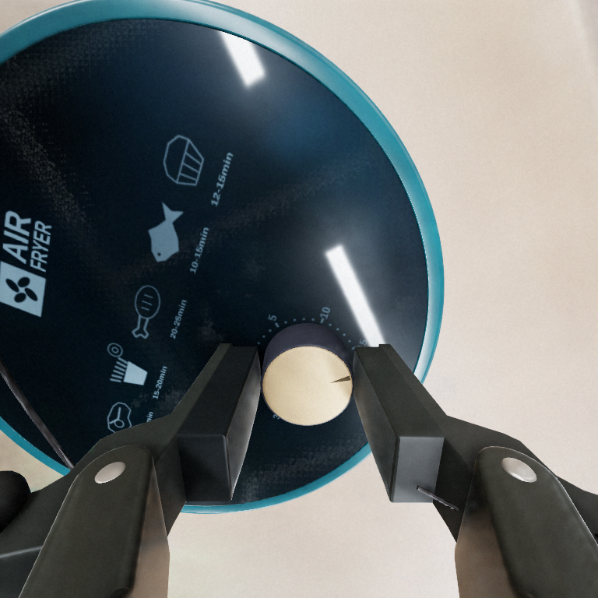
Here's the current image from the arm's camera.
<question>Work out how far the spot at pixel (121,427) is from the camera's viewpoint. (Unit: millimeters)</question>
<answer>114 mm or so.</answer>
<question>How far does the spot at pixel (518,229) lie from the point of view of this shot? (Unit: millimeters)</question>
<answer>I'd estimate 339 mm.</answer>
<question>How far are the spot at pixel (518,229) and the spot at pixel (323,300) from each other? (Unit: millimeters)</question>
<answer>Approximately 388 mm.</answer>
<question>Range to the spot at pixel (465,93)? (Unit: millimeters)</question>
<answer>Around 298 mm.</answer>
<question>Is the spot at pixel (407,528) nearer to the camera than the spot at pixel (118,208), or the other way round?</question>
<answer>the spot at pixel (118,208)</answer>
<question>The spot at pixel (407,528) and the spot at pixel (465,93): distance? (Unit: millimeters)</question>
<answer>approx 717 mm</answer>
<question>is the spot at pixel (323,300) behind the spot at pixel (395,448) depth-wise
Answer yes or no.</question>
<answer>Yes</answer>
